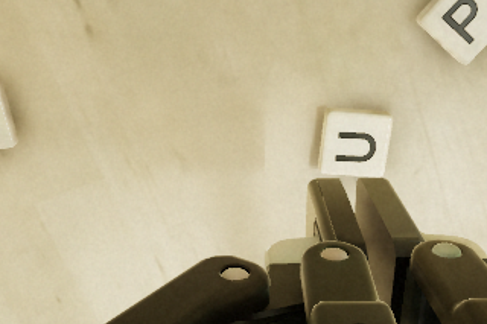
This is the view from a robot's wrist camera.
Query: Up or down in the image to point at pixel (181, 73)?
Result: up
Query: depth from camera for pixel (181, 73)
(Unit: inches) Just the number.
Result: 7.8
Query: Checking alignment with pixel (181, 73): does the arm go left or right?
Result: left
